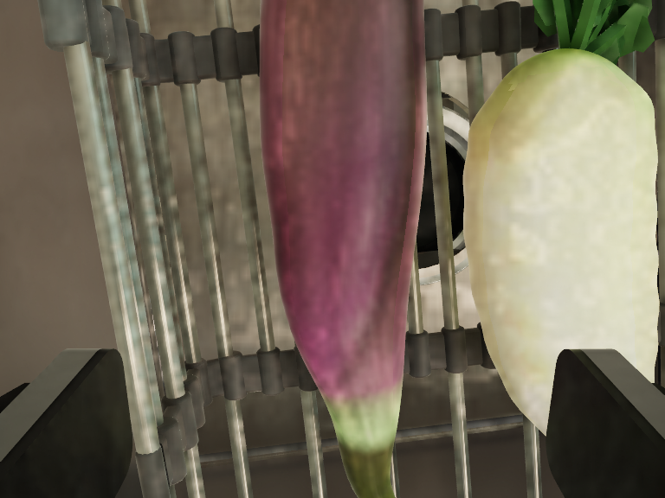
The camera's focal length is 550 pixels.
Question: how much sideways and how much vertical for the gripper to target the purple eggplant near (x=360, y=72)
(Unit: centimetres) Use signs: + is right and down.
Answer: (0.6, -5.0)

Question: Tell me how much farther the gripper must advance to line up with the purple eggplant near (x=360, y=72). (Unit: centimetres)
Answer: 7.6

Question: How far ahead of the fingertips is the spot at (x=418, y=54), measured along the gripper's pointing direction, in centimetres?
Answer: 8.8

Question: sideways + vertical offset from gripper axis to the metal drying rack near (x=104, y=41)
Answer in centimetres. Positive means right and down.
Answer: (-5.6, -5.7)

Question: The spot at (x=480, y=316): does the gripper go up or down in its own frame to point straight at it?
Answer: down

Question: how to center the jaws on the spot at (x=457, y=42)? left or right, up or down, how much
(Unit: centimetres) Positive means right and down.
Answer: (4.2, -6.0)

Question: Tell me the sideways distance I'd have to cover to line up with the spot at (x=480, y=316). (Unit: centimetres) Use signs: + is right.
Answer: 4.5

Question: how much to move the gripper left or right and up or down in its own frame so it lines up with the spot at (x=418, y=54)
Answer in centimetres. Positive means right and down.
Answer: (2.3, -5.4)

